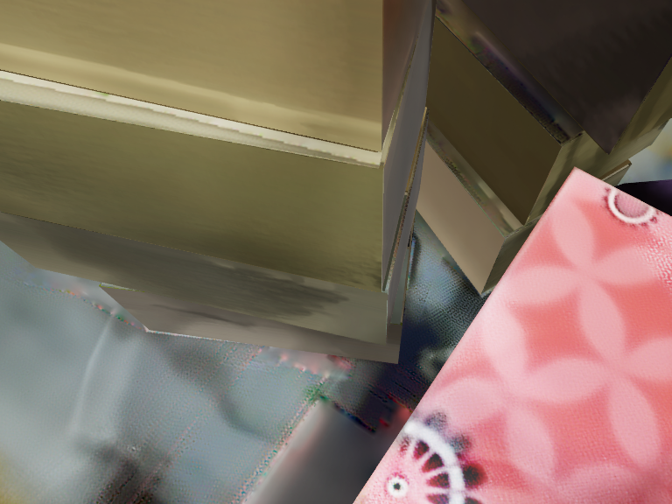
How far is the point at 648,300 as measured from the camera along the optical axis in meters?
0.400

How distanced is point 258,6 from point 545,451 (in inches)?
12.43

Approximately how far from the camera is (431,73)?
96.5cm

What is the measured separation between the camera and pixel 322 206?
1.789 ft

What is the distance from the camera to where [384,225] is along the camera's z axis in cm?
57.1

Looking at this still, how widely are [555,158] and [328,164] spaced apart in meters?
0.431

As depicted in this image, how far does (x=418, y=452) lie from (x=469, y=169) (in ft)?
2.356

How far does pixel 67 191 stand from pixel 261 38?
374 mm

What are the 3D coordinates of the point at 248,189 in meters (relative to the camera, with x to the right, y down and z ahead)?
(-0.078, -0.056, 0.550)

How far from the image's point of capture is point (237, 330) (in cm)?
110.6

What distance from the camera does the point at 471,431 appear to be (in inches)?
14.70

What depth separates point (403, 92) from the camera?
0.499 meters

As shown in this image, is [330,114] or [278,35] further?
[330,114]

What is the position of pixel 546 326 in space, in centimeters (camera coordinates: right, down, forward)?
(13.7, 4.9, 39.7)

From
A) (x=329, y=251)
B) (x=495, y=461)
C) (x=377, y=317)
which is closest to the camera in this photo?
(x=495, y=461)

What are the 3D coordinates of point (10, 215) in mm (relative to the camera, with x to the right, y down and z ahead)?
(-422, -47, 793)

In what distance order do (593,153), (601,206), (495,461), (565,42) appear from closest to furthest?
(495,461)
(601,206)
(565,42)
(593,153)

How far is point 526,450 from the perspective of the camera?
36.7 centimetres

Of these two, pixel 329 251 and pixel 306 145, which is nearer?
pixel 306 145

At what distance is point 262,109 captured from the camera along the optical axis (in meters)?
0.461

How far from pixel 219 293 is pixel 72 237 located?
21.0 centimetres

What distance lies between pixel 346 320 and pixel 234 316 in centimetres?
25.6
